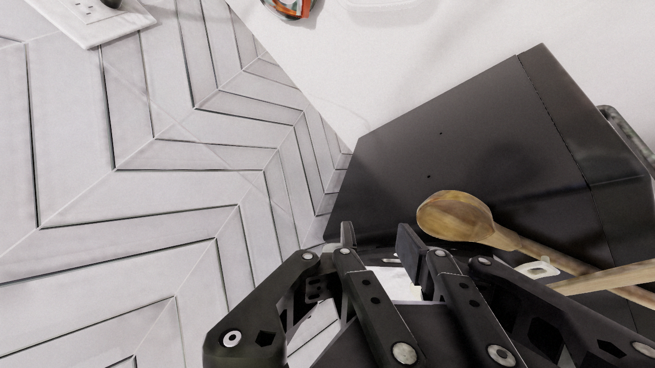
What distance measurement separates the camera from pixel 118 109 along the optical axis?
0.307m

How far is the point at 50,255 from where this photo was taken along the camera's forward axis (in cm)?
23.4

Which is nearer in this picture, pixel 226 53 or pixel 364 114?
pixel 226 53

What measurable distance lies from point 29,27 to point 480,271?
48.9 cm

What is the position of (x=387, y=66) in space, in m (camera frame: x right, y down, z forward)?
(0.125, -0.243, 0.488)

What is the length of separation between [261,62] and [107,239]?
430 millimetres

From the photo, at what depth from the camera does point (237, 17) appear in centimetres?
50.2

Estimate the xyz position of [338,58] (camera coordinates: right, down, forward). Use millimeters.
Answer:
(24, -271, 505)

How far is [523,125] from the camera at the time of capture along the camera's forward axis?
0.287 m

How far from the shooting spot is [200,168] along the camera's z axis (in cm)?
36.2

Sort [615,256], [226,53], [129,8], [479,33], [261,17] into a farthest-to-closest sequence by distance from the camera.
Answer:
[261,17], [226,53], [479,33], [129,8], [615,256]

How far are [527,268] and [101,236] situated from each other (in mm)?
457

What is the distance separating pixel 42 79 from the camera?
0.263 meters

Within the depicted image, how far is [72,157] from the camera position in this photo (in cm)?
26.4

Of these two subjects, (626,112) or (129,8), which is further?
(626,112)

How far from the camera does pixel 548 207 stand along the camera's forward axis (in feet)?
0.746

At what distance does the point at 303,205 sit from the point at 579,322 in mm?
436
